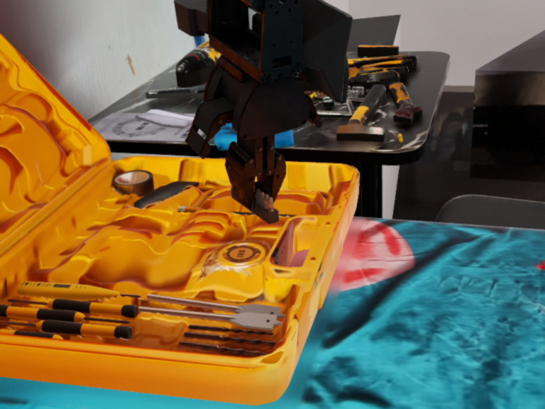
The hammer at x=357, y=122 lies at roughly 101.1cm from the camera.
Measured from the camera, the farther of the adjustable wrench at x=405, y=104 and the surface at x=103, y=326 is the adjustable wrench at x=405, y=104.
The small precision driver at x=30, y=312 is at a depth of 63.6cm.
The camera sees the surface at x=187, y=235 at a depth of 73.4cm.
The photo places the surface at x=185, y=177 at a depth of 86.8cm.
